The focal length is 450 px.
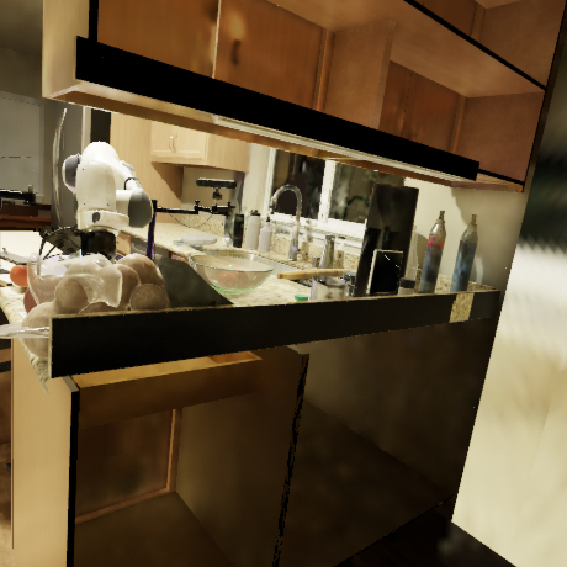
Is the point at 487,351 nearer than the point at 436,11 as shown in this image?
No

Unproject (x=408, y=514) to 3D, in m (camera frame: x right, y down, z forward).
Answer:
(0.489, 0.902, 1.712)

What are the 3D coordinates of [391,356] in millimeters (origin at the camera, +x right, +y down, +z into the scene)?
(516, 351, 2114)

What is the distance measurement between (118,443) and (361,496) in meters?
0.969

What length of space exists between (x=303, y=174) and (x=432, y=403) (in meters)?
1.477

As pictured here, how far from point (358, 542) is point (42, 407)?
3.785 ft

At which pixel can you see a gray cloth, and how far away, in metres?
(180, 286), 0.883 metres

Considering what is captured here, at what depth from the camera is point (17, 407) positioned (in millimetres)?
1222

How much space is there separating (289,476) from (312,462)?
0.858 m

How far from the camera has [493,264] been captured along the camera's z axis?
5.649 ft

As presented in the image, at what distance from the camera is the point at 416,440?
201.1 centimetres

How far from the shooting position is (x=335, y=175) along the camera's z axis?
8.169ft

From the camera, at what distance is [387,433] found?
7.012ft

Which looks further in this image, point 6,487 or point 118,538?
point 6,487

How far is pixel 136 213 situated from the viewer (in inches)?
45.29

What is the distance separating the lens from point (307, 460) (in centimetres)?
199.8

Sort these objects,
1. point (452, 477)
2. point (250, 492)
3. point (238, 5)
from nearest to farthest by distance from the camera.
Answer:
point (238, 5), point (250, 492), point (452, 477)

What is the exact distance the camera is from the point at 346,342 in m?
2.338
